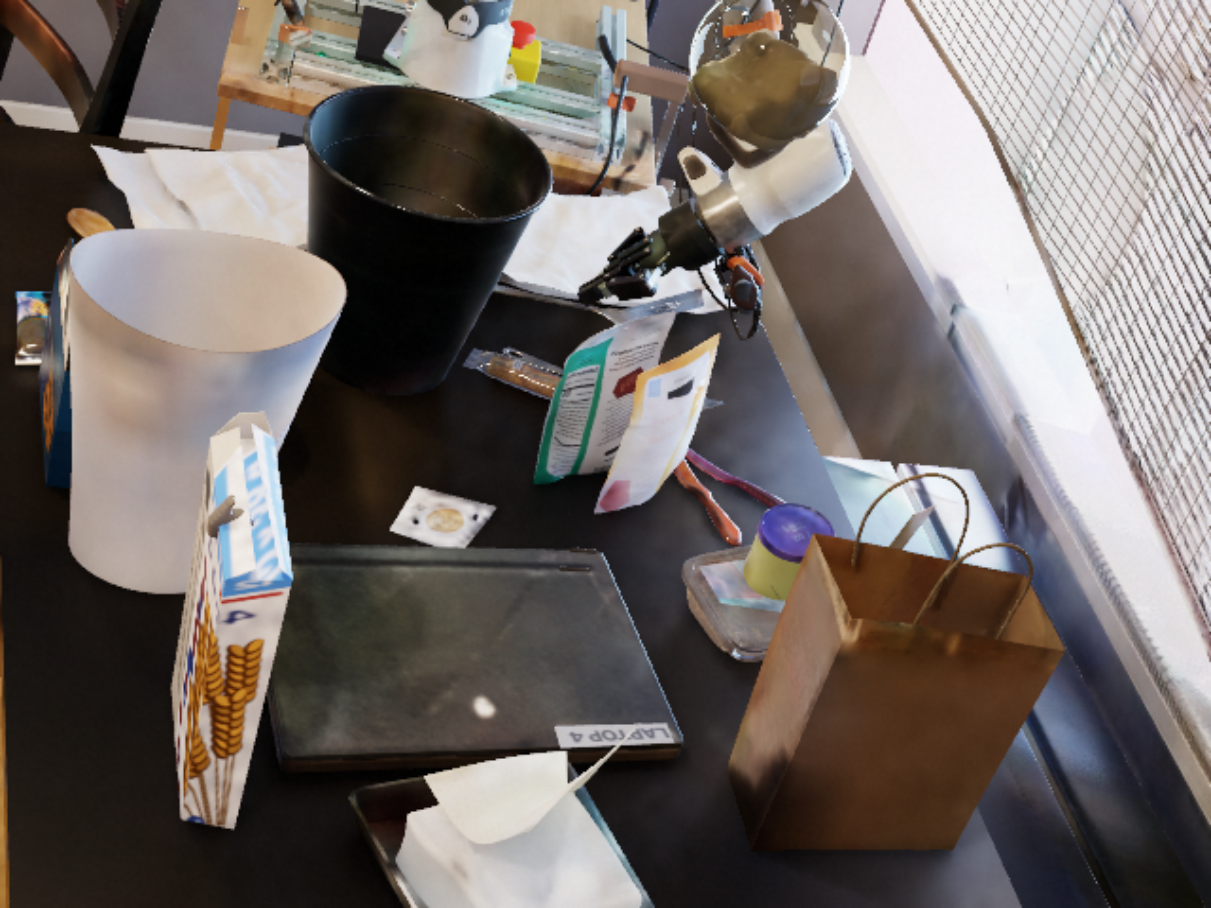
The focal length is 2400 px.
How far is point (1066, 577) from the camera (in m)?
3.373
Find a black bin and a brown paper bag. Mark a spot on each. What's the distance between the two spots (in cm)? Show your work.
Black bin: pixel (409, 222), depth ≈ 250.2 cm
Brown paper bag: pixel (928, 702), depth ≈ 220.1 cm
Gap in the image plane ≈ 68.7 cm
Depth gap = 250.2 - 220.1 = 30.1 cm
Distance = √(gap in the image plane² + depth gap²) = √(68.7² + 30.1²) = 75.0 cm
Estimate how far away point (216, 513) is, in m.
1.958
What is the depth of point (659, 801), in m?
2.278
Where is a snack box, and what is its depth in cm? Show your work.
Pixel: (218, 729)
Edge pixels: (201, 822), (266, 416)
Apparent span = √((266 - 201)² + (822 - 416)²) = 411 px
True span ≈ 35.9 cm
Depth = focal length × true span / apparent span = 2400 × 35.9 / 411 = 209.6 cm
